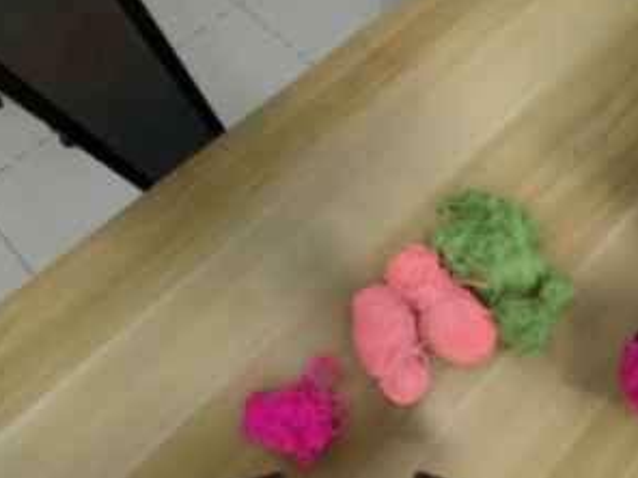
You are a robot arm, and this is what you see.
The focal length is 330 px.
Which one are the fingertips closer to: the spot at x=475, y=336 or the loose tangled pink yarn near x=292, y=427? -> the loose tangled pink yarn near x=292, y=427
Tell the distance of the fingers tips to the salmon pink yarn skein near x=384, y=321. In metres, please. -> 0.092 m
What's the distance to the spot at x=619, y=466 from the camera position? In metres, please. -> 0.245 m
You're trying to reach the spot at x=619, y=466. Move left or right? -> right
Tell the distance of the fingers tips to the spot at x=354, y=410. In metres, please. -> 0.077 m
